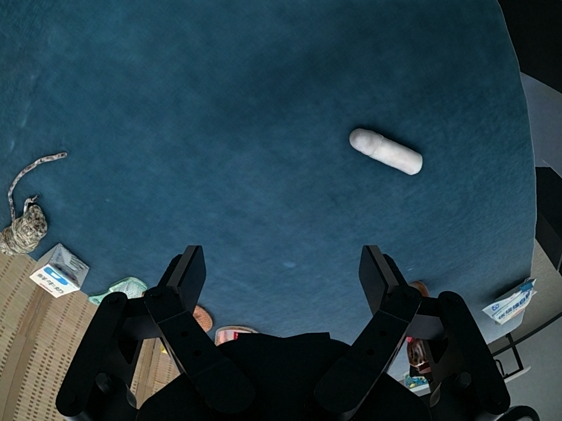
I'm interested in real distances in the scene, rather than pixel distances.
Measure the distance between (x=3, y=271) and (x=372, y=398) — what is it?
1.020 meters

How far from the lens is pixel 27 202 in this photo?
0.256m

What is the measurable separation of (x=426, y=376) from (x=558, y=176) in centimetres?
58.0

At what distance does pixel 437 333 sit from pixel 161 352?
121.2 centimetres

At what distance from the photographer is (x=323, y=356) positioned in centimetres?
7.7

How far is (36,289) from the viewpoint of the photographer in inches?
24.88

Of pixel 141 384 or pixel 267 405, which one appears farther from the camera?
pixel 141 384

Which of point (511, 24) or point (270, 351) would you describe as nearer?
point (270, 351)

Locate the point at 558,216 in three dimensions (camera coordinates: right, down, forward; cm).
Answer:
(63.4, 1.3, 40.5)

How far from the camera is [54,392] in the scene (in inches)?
20.64

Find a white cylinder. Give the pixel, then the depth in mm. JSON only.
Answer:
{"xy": [409, 160], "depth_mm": 230}

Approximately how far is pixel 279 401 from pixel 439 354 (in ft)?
0.235

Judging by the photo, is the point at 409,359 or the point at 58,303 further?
the point at 58,303

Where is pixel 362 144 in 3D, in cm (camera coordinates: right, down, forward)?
(6.8, -5.5, 21.9)

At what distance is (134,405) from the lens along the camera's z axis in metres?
0.066

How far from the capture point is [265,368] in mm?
72

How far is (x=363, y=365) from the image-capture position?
66mm

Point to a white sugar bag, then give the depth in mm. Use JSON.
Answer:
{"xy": [496, 309], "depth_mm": 437}

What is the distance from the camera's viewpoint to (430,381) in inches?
14.56
